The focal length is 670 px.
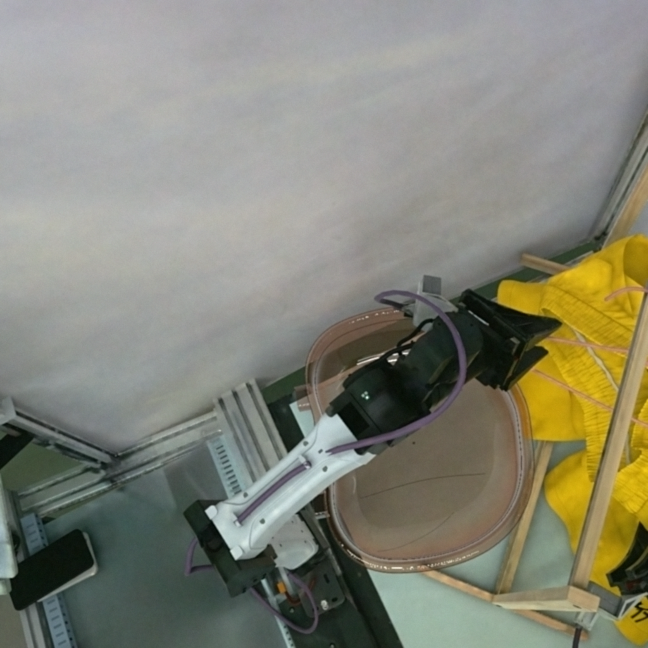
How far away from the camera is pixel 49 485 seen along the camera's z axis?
1.274 meters

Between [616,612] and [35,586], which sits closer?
[616,612]

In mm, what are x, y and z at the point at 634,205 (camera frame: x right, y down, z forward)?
(464, -177, 1007)

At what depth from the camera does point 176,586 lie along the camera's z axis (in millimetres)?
1164

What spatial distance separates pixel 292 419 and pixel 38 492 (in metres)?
0.493

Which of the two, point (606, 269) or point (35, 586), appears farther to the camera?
point (35, 586)

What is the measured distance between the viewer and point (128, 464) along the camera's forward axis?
4.129 ft

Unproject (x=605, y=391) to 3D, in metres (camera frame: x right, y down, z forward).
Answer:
(0.399, 0.095, 0.953)

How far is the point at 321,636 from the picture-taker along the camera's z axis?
3.613 feet

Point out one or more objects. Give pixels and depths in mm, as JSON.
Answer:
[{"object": "wooden clothes rack", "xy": [578, 593], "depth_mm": 532}, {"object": "black phone", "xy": [73, 561], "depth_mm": 1157}]

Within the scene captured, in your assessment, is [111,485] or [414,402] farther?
[111,485]

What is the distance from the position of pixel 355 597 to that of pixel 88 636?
462 millimetres

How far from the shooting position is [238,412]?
1.267 m

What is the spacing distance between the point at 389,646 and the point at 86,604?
527mm

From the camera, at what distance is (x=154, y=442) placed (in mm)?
1277

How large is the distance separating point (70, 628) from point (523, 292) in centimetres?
96.8

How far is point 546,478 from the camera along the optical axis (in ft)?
3.669

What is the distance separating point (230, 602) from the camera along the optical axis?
3.749 ft
